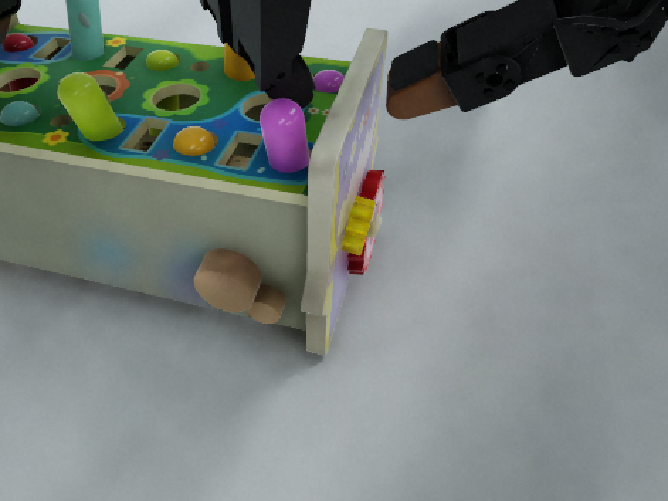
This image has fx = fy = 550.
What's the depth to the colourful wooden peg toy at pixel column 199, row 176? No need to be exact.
23 centimeters

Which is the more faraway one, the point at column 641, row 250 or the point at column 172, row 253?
the point at column 641, row 250

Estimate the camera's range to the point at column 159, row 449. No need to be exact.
27 centimeters

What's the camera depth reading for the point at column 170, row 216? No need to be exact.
26 centimeters

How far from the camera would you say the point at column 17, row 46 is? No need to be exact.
30 centimeters

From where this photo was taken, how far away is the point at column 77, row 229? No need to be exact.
28 centimeters

